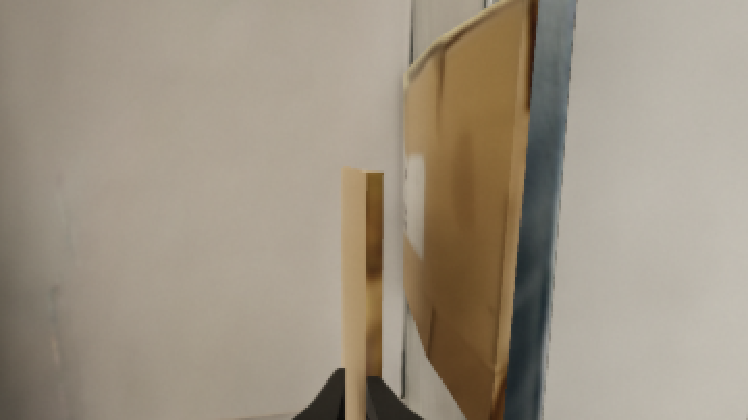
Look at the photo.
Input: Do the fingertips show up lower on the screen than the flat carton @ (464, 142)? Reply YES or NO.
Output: YES.
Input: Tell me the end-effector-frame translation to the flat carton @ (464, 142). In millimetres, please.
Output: The gripper should go 53 mm right, 70 mm up and 88 mm forward.
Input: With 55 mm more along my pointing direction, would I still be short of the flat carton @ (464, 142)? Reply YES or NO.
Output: YES.
